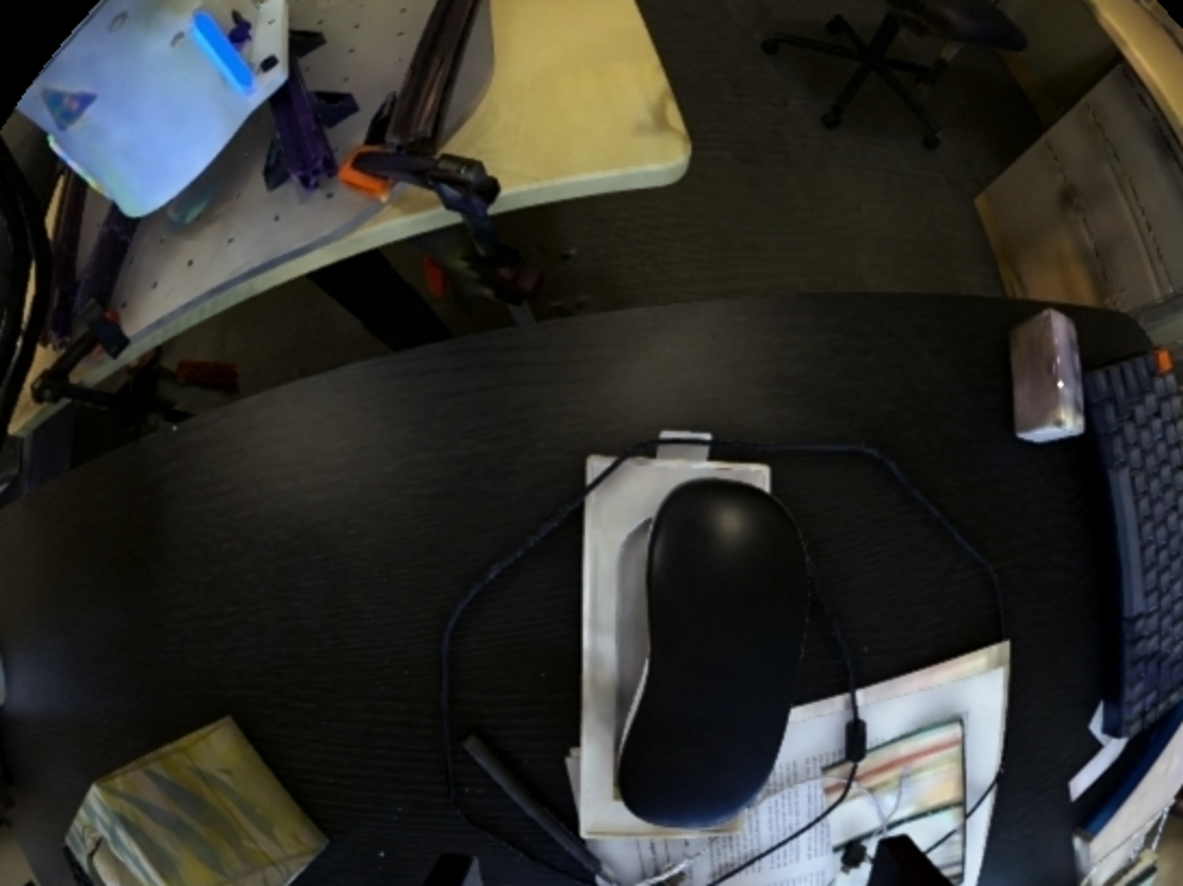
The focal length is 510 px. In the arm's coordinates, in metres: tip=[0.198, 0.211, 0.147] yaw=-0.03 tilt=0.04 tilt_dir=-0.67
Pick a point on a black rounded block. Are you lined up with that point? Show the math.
Black rounded block: pixel (742, 579)
Going straight down, the gripper lands at: (646, 707)
Gap right in the picture ≈ 0.038 m
Gap up in the picture ≈ 0.055 m
Picture right, in the arm's axes = (cos(yaw), sin(yaw)) = (cos(-0.03), sin(-0.03)) = (1.000, -0.030)
Picture up, in the arm's axes = (-sin(yaw), cos(yaw)) = (0.030, 1.000)
Move = gap right × picture right + gap up × picture up = 0.038 × (1.000, -0.030) + 0.055 × (0.030, 1.000) = (0.040, 0.054) m
Goal = tip + move = (0.198, 0.211) + (0.040, 0.054) = (0.238, 0.265) m
Length of the move = √(0.040² + 0.054²) = 0.067 m
Lined up (within 0.02 m)? 0.067 ≥ 0.02, so no
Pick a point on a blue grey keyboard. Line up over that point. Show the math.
Blue grey keyboard: pixel (1138, 620)
Going straight down, the gripper lands at: (646, 707)
Gap right in the picture ≈ 0.379 m
Gap up in the picture ≈ 0.001 m
Picture right, in the arm's axes = (cos(yaw), sin(yaw)) = (cos(-0.03), sin(-0.03)) = (1.000, -0.030)
Picture up, in the arm's axes = (-sin(yaw), cos(yaw)) = (0.030, 1.000)
Move = gap right × picture right + gap up × picture up = 0.379 × (1.000, -0.030) + 0.001 × (0.030, 1.000) = (0.379, -0.010) m
Goal = tip + move = (0.198, 0.211) + (0.379, -0.010) = (0.577, 0.201) m
Length of the move = √(0.379² + (-0.010)²) = 0.379 m
Lined up before the move (within 0.02 m)? 0.379 ≥ 0.02, so no
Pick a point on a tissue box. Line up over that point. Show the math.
Tissue box: pixel (211, 876)
Going straight down, the gripper lands at: (646, 707)
Gap right in the picture ≈ -0.231 m
Gap up in the picture ≈ -0.112 m
Picture right, in the arm's axes = (cos(yaw), sin(yaw)) = (cos(-0.03), sin(-0.03)) = (1.000, -0.030)
Picture up, in the arm's axes = (-sin(yaw), cos(yaw)) = (0.030, 1.000)
Move = gap right × picture right + gap up × picture up = -0.231 × (1.000, -0.030) + (-0.112) × (0.030, 1.000) = (-0.234, -0.105) m
Goal = tip + move = (0.198, 0.211) + (-0.234, -0.105) = (-0.036, 0.106) m
Length of the move = √((-0.234)² + (-0.105)²) = 0.256 m
Lined up before the move (within 0.02 m)? 0.256 ≥ 0.02, so no
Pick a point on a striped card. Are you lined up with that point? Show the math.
Striped card: pixel (937, 748)
Going straight down, the gripper lands at: (646, 707)
Gap right in the picture ≈ 0.187 m
Gap up in the picture ≈ -0.064 m
Picture right, in the arm's axes = (cos(yaw), sin(yaw)) = (cos(-0.03), sin(-0.03)) = (1.000, -0.030)
Picture up, in the arm's axes = (-sin(yaw), cos(yaw)) = (0.030, 1.000)
Move = gap right × picture right + gap up × picture up = 0.187 × (1.000, -0.030) + (-0.064) × (0.030, 1.000) = (0.185, -0.070) m
Goal = tip + move = (0.198, 0.211) + (0.185, -0.070) = (0.383, 0.141) m
Length of the move = √(0.185² + (-0.070)²) = 0.198 m
Lined up (within 0.02 m)? 0.198 ≥ 0.02, so no
